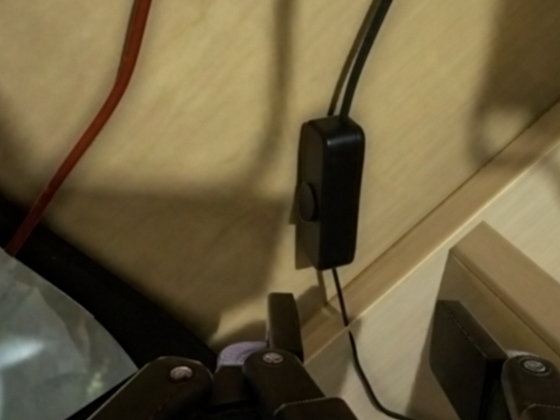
Seen from the camera, of the lamp cord switch located at (x=327, y=238) and the red cable located at (x=142, y=1) the further one is the lamp cord switch.
Seen from the camera, of the spot at (x=358, y=99) and the spot at (x=452, y=327) the further one is the spot at (x=358, y=99).
Seen from the camera, of the spot at (x=35, y=198) and the spot at (x=295, y=390) the further one is the spot at (x=35, y=198).
Seen from the camera, of the spot at (x=119, y=132) and the spot at (x=377, y=211) the further one is the spot at (x=377, y=211).
The depth at the spot at (x=441, y=59) is 20.7 cm.
The distance separating the red cable located at (x=142, y=1) and the lamp cord switch located at (x=327, y=238) is roughly 10.3 cm.
